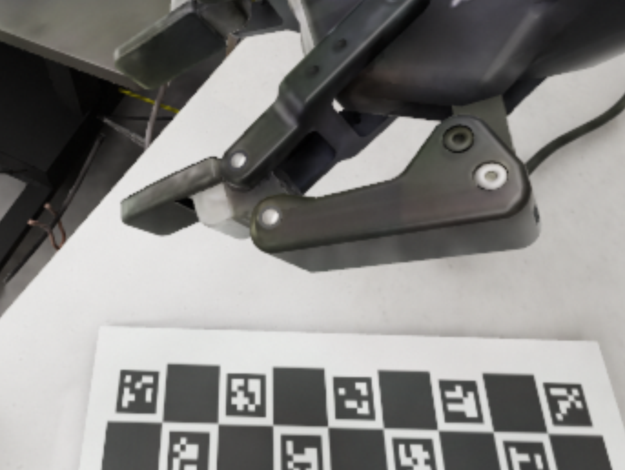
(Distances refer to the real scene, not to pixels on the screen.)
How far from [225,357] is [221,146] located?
0.149m

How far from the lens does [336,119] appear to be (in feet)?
0.417

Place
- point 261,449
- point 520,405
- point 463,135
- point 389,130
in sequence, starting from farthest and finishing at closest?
point 389,130 → point 520,405 → point 261,449 → point 463,135

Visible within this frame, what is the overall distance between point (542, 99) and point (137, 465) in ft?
1.333

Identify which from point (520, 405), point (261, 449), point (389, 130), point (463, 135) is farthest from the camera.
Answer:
point (389, 130)

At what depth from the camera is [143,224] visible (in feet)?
0.487

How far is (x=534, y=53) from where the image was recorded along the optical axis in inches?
4.27

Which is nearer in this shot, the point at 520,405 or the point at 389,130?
the point at 520,405

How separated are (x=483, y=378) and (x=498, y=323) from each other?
2.03 inches

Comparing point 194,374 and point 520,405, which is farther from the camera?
point 520,405

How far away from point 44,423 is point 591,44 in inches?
11.66

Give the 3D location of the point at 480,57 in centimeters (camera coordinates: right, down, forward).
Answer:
(3.4, -3.8, 10.9)

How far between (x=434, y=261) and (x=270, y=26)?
0.786ft

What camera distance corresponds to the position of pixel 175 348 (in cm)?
29.3

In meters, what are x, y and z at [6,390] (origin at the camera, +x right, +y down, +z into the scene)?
(-0.172, 0.087, 0.271)

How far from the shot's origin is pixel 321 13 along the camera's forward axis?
13.0cm

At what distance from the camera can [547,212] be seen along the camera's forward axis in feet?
1.325

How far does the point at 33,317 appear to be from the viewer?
0.287m

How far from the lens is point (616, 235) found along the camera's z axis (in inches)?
16.15

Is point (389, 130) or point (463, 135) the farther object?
point (389, 130)

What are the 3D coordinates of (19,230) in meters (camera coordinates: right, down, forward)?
(-0.652, -0.009, 1.036)

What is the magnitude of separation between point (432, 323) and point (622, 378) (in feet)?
0.399

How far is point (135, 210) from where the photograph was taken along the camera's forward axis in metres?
0.142
